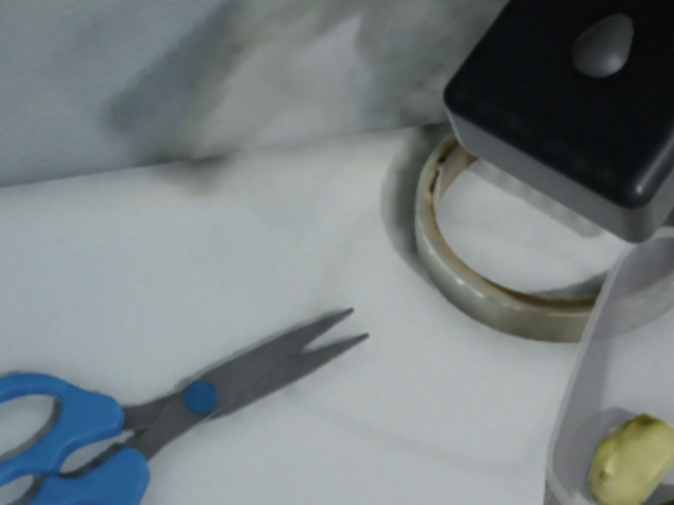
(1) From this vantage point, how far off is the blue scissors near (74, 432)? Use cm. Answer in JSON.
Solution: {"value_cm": 36.8}
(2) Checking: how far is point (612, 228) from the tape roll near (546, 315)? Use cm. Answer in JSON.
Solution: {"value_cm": 14.9}
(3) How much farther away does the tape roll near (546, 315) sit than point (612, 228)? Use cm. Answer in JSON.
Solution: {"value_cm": 14.7}
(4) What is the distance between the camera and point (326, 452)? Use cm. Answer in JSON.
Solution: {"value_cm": 36.5}
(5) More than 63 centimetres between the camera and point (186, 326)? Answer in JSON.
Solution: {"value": false}
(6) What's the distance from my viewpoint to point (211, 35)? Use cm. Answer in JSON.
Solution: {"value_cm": 38.7}
